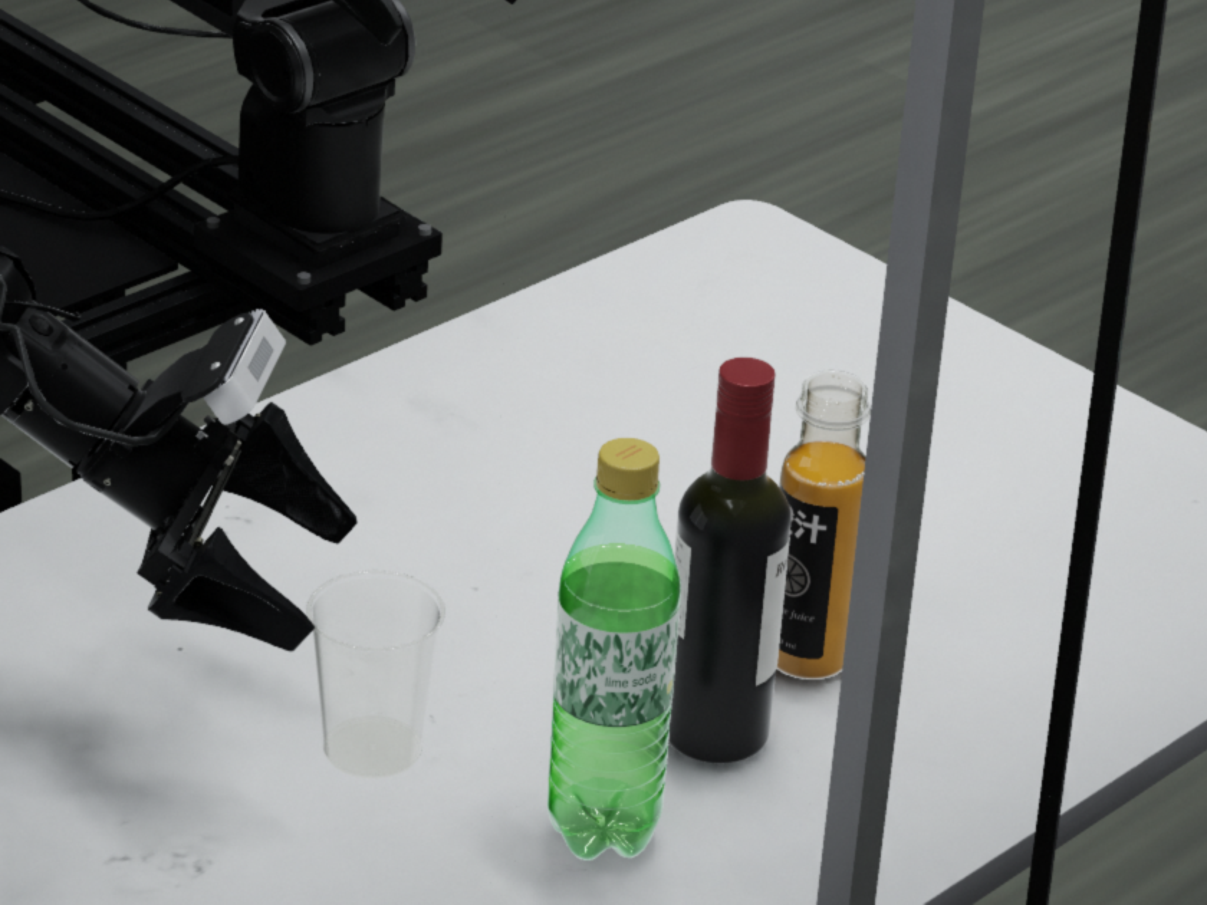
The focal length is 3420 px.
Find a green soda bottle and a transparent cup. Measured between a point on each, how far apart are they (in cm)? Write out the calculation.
Green soda bottle: at (624, 708), depth ≈ 172.8 cm
Transparent cup: at (377, 616), depth ≈ 185.1 cm
Gap across the image ≈ 14.3 cm
Depth gap = 185.1 - 172.8 = 12.3 cm
Distance = √(gap across the image² + depth gap²) = √(14.3² + 12.3²) = 18.9 cm
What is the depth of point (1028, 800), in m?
1.863
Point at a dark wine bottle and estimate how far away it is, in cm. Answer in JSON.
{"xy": [740, 628], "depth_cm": 182.1}
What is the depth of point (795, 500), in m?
1.883
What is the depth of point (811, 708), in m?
1.919
